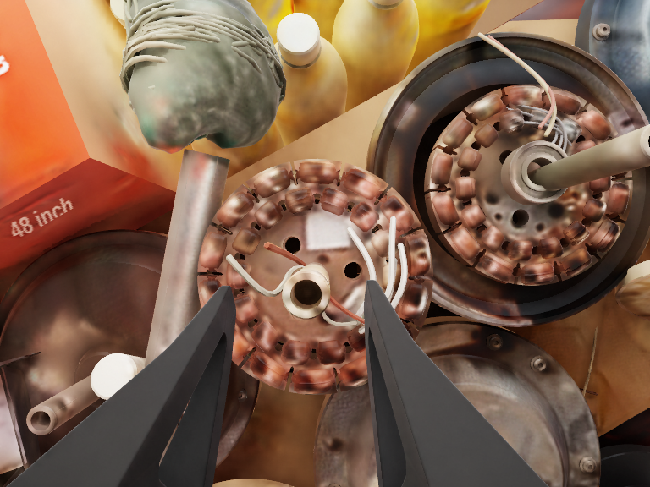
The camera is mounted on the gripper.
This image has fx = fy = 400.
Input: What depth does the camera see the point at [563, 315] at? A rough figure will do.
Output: Its depth is about 24 centimeters.
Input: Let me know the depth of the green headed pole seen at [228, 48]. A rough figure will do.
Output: Around 20 centimeters.
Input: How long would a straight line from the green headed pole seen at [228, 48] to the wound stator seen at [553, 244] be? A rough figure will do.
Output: 21 centimeters
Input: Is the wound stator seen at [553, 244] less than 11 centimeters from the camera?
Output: no
